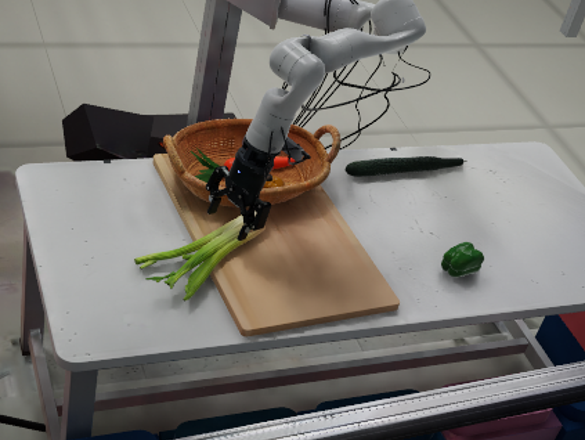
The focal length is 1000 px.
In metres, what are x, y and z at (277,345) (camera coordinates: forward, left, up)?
(1.945, 0.030, -0.243)

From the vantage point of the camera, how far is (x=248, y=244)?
210.8 centimetres

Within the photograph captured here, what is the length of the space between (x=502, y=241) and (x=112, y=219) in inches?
35.18

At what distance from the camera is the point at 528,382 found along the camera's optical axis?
6.652 feet

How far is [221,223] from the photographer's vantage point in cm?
214.4

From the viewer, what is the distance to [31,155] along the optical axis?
3142 mm

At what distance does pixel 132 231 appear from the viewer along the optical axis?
6.877 ft

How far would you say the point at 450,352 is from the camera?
2688 mm

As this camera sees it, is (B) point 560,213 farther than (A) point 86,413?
Yes

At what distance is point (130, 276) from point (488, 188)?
3.166 feet

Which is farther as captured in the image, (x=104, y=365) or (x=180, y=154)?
(x=180, y=154)

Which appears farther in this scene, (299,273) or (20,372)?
(20,372)

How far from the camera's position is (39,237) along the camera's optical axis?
6.651 ft

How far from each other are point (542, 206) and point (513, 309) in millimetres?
420

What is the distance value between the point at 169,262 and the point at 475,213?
0.77 metres

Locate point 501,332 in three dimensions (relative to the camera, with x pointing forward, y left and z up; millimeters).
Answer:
(2926, -610, -329)

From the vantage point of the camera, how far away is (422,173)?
2.48m
